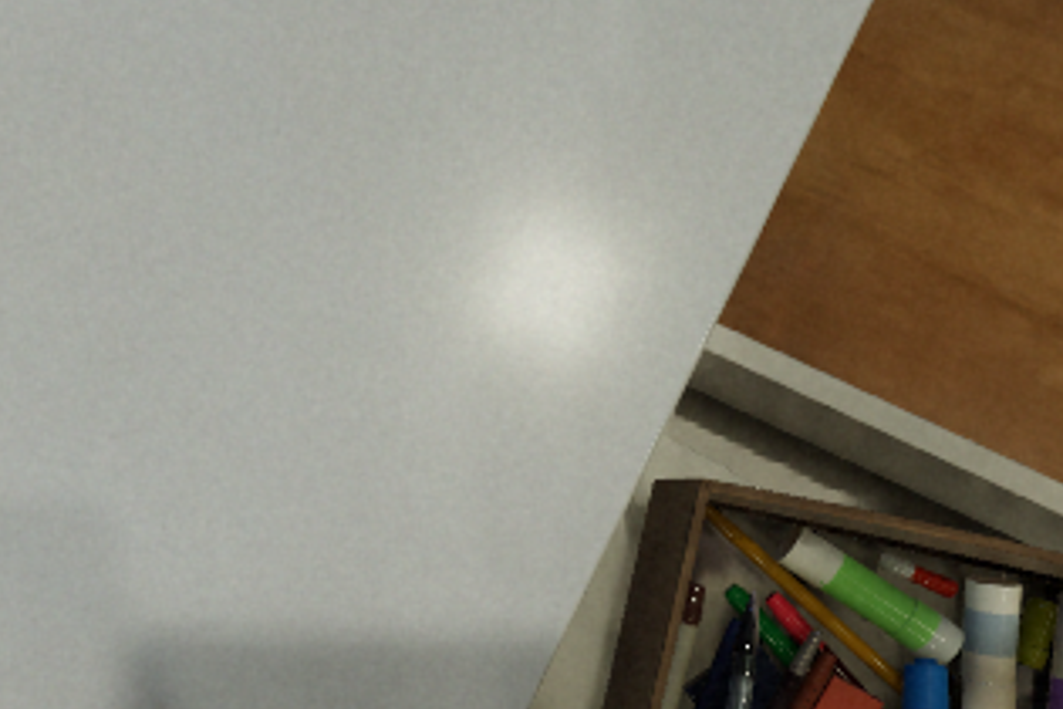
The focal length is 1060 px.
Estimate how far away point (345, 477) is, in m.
0.18
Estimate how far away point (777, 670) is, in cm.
43.4
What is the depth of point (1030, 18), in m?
0.92
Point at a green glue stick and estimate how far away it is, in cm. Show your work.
Pixel: (862, 595)
Endpoints: (783, 537), (957, 654)
Size in pixels = √((957 − 783)² + (654 − 537)²) = 210 px
Actual size ≈ 8.1 cm
Depth = focal length × actual size / size in pixels = 1060 × 8.1 / 210 = 40.9 cm
